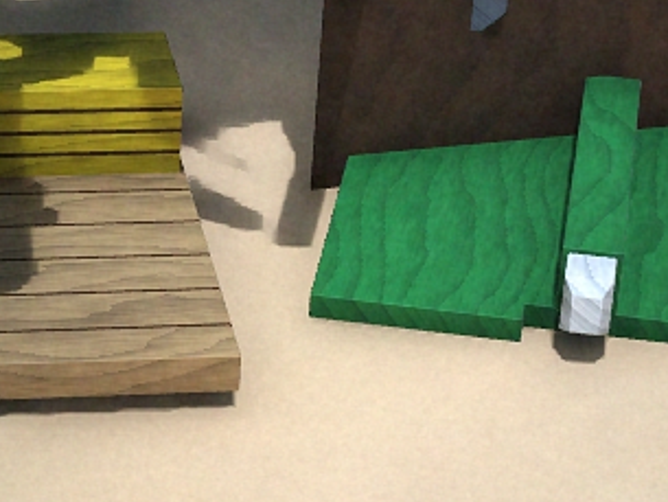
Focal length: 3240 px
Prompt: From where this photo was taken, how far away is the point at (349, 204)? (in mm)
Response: Maybe 558 millimeters.

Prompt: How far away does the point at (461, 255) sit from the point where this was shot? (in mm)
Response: 544 millimeters from the camera.

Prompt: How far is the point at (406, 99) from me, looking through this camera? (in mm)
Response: 572 millimeters or so.

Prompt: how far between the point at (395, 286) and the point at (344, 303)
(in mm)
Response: About 10 millimeters apart.

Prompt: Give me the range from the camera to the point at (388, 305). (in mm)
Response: Depth: 529 millimeters.

